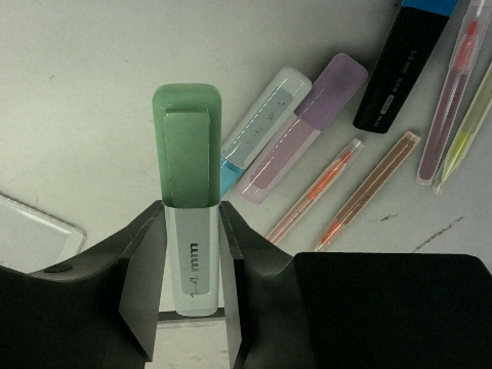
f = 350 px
<question>distance from fingertips to the light blue capped highlighter @ (248, 146)?</question>
<answer>approx. 10.2 centimeters</answer>
<question>Measured only along the gripper's pointing direction, how far away from the fingertips is the purple capped highlighter @ (281, 163)?</question>
<answer>approx. 7.3 centimeters</answer>
<question>Is the gripper currently to the right of the purple capped highlighter @ (281, 163), so that it must move left?</question>
<answer>no</answer>
<question>With respect to the gripper, is the brown pen @ (363, 199) located on the left or on the right?</question>
<answer>right</answer>
<question>Determine whether the black highlighter @ (387, 74) is within 40 centimeters of the end-effector fingertips.</question>
<answer>yes</answer>
<question>remaining TCP advance to the brown pen @ (363, 199)?</question>
<answer>approx. 6.3 centimeters</answer>
